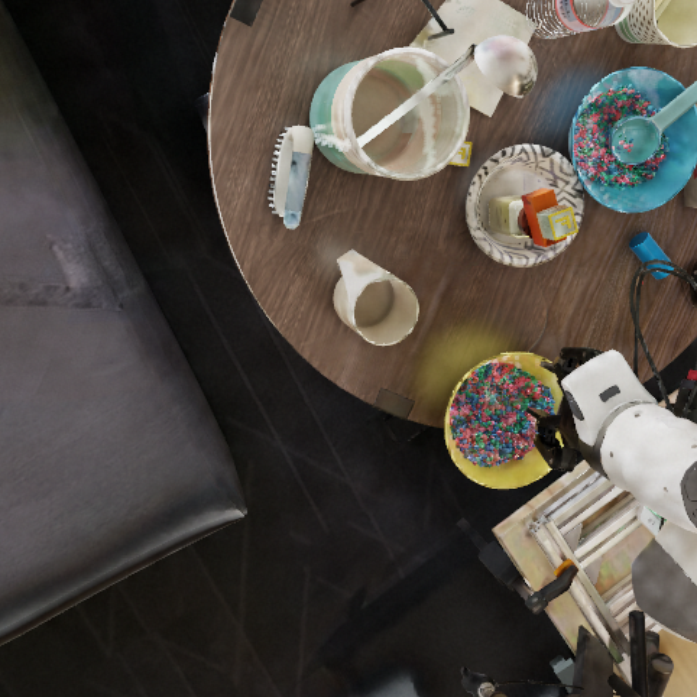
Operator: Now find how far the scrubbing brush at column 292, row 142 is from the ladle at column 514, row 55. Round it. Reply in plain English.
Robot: The vector from the ladle at column 514, row 55 to the scrubbing brush at column 292, row 142 has a length of 31 cm.
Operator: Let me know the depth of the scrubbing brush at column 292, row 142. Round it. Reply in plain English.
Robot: From the lens, the scrubbing brush at column 292, row 142 is about 103 cm away.
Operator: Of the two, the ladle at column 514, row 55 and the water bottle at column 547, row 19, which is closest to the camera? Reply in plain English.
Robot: Measured from the camera, the closer of the ladle at column 514, row 55 and the water bottle at column 547, row 19 is the ladle.
